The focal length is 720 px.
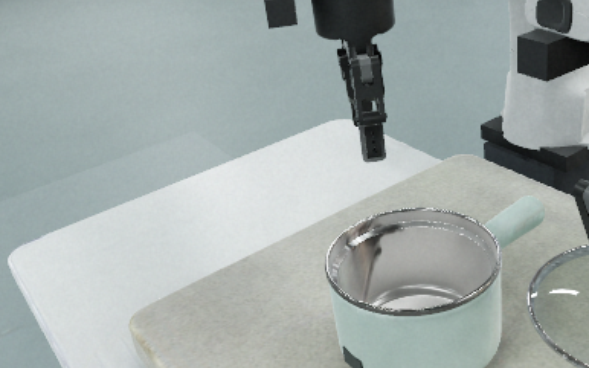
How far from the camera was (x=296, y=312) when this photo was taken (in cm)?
76.2

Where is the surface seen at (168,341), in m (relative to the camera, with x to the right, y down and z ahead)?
(-0.126, 0.159, 0.756)

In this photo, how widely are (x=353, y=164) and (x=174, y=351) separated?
484 millimetres

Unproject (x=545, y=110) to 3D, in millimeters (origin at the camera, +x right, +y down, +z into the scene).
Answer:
(366, -106, 1017)

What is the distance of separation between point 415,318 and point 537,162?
21.77 inches

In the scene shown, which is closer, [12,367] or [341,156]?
[341,156]

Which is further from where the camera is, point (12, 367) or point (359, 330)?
point (12, 367)

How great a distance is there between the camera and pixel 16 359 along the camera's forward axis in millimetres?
2098

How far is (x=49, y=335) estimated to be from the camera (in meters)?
0.873

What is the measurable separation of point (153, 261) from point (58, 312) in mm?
130

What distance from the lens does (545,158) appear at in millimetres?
1035

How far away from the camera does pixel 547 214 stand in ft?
2.768

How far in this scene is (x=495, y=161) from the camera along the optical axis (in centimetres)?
112.0

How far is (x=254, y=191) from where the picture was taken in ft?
3.607

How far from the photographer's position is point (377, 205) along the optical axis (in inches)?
36.30

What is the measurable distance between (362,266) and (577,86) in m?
0.491

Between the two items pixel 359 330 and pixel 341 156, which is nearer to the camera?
pixel 359 330

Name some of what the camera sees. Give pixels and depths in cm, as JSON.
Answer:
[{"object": "green pot", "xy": [411, 292], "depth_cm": 74.6}]
